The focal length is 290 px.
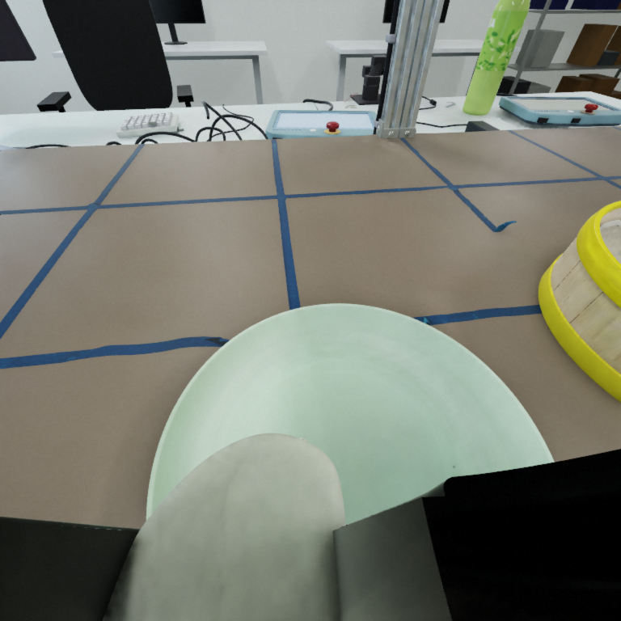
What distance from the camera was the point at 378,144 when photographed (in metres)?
0.543

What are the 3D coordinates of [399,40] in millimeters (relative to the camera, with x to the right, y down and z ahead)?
(141, -428, 464)

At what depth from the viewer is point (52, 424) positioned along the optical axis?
0.185 m

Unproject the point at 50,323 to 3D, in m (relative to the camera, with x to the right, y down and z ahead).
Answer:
(-0.215, 0.011, 0.242)

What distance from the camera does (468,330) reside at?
0.239 m

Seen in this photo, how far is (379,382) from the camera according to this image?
0.655ft

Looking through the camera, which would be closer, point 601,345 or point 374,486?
point 374,486

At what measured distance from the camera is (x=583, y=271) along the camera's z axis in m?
0.215

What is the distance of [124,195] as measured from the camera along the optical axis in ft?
1.309

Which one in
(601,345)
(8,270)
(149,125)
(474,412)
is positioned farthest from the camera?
(149,125)

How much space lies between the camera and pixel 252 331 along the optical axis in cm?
20.1

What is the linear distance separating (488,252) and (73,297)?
0.410m

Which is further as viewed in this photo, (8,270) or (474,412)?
(8,270)

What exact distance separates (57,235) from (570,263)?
50.6cm

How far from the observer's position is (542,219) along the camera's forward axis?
1.180 ft

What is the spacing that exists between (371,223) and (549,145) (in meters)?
0.461

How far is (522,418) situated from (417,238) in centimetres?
22.0
